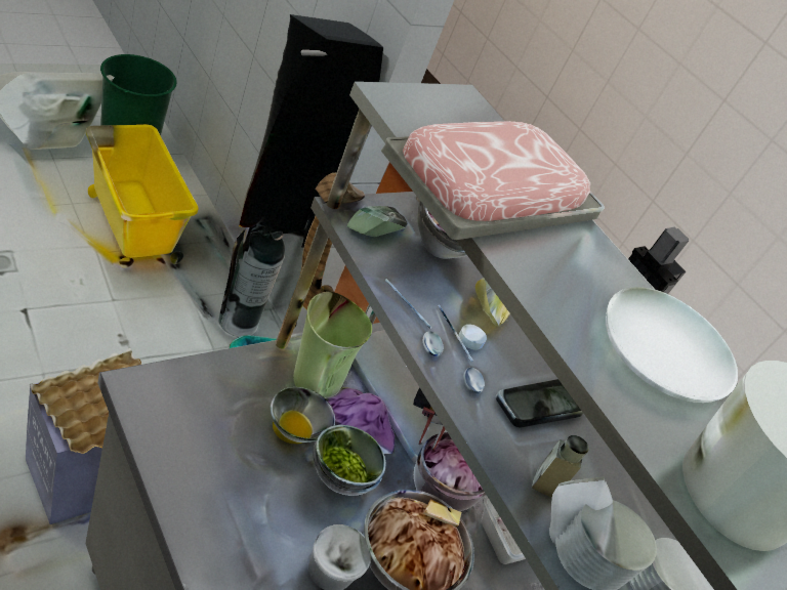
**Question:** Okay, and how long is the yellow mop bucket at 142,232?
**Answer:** 1.9 ft.

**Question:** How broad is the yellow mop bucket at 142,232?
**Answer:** 1.1 ft.

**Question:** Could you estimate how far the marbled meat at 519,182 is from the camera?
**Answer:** 4.3 ft.

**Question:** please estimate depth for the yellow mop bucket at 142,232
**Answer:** 9.9 ft.

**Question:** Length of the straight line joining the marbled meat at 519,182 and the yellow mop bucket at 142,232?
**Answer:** 6.7 ft.

